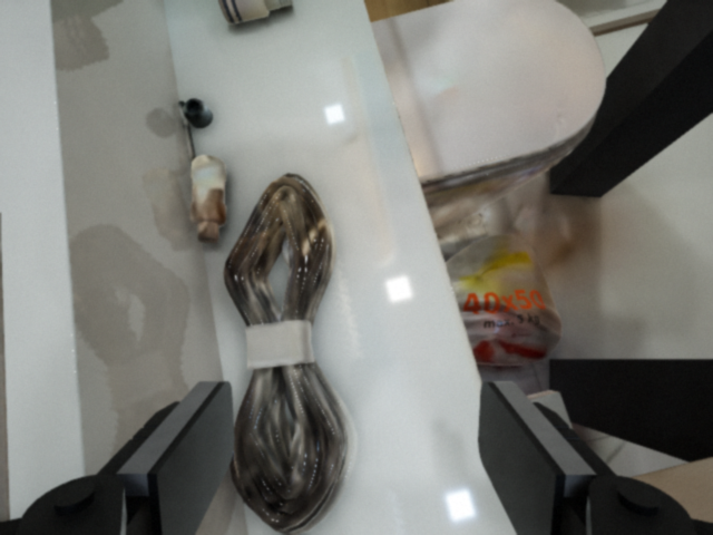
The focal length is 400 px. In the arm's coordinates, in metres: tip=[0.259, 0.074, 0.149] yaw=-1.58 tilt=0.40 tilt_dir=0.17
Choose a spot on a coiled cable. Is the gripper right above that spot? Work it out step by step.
Coiled cable: at (296, 221)
Where the gripper would land: (371, 388)
Gap right in the picture ≈ -0.038 m
Gap up in the picture ≈ 0.084 m
Picture right, in the arm's axes = (cos(yaw), sin(yaw)) = (cos(-1.58), sin(-1.58)) = (-0.009, -1.000)
Picture up, in the arm's axes = (-sin(yaw), cos(yaw)) = (1.000, -0.009)
Move = gap right × picture right + gap up × picture up = -0.038 × (-0.009, -1.000) + 0.084 × (1.000, -0.009) = (0.084, 0.037) m
New position = tip + move = (0.259, 0.074) + (0.084, 0.037) = (0.343, 0.111) m
Distance to move = √(0.084² + 0.037²) = 0.092 m
Lined up (within 0.02 m)? 0.092 ≥ 0.02, so no
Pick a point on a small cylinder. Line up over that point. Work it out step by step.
Small cylinder: at (210, 190)
Where the gripper would land: (371, 388)
Gap right in the picture ≈ -0.087 m
Gap up in the picture ≈ 0.104 m
Picture right, in the arm's axes = (cos(yaw), sin(yaw)) = (cos(-1.58), sin(-1.58)) = (-0.009, -1.000)
Picture up, in the arm's axes = (-sin(yaw), cos(yaw)) = (1.000, -0.009)
Move = gap right × picture right + gap up × picture up = -0.087 × (-0.009, -1.000) + 0.104 × (1.000, -0.009) = (0.105, 0.086) m
New position = tip + move = (0.259, 0.074) + (0.105, 0.086) = (0.364, 0.160) m
Distance to move = √(0.105² + 0.086²) = 0.136 m
Already lined up (within 0.02 m)? 0.136 ≥ 0.02, so no
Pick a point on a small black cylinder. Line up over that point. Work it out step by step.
Small black cylinder: at (202, 114)
Where the gripper would land: (371, 388)
Gap right in the picture ≈ -0.099 m
Gap up in the picture ≈ 0.156 m
Picture right, in the arm's axes = (cos(yaw), sin(yaw)) = (cos(-1.58), sin(-1.58)) = (-0.009, -1.000)
Picture up, in the arm's axes = (-sin(yaw), cos(yaw)) = (1.000, -0.009)
Move = gap right × picture right + gap up × picture up = -0.099 × (-0.009, -1.000) + 0.156 × (1.000, -0.009) = (0.157, 0.098) m
New position = tip + move = (0.259, 0.074) + (0.157, 0.098) = (0.416, 0.172) m
Distance to move = √(0.157² + 0.098²) = 0.185 m
Already lined up (within 0.02 m)? 0.185 ≥ 0.02, so no
